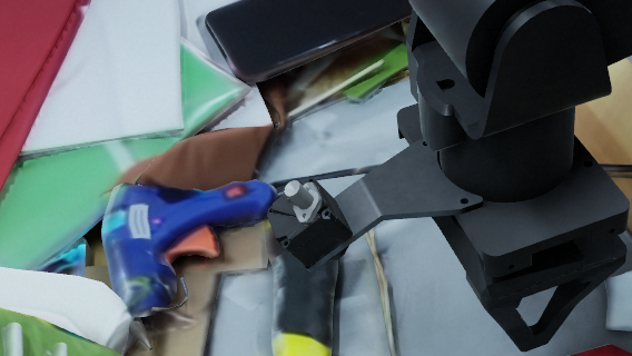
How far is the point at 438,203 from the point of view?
438 millimetres

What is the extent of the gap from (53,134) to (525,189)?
1.321ft

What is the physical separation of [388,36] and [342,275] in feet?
0.781

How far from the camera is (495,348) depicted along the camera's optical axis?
0.596m

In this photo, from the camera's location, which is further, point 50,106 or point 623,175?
point 50,106

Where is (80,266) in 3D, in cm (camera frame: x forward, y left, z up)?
(67.9, 15.2, -5.7)

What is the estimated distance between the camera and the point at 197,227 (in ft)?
2.218

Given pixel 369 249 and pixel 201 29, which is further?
pixel 201 29

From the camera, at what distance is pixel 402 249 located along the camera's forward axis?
0.661 metres

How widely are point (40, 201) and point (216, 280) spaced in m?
0.140

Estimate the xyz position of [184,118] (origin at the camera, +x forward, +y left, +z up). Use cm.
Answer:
(73.9, 9.2, 4.2)

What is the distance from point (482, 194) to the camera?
1.436 ft

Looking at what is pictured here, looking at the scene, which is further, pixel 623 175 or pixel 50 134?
pixel 50 134

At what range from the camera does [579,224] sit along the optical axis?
1.388ft

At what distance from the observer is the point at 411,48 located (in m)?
0.440

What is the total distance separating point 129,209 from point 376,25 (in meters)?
0.232

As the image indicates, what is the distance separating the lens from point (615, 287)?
60.9cm
